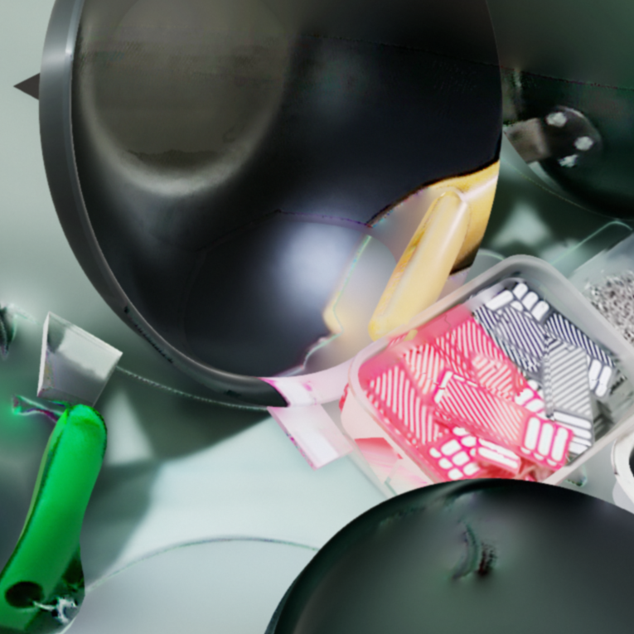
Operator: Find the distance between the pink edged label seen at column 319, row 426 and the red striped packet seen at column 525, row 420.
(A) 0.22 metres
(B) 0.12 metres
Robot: (B) 0.12 metres
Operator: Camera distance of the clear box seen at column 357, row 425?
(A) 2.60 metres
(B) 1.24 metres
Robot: (B) 1.24 metres
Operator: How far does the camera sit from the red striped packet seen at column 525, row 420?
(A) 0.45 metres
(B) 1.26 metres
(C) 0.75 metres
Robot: (B) 1.26 metres
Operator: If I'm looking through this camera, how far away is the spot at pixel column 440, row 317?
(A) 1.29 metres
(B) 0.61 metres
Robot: (A) 1.29 metres
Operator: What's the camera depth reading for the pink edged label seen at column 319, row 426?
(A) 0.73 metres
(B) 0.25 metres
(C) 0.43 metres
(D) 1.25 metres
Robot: (D) 1.25 metres
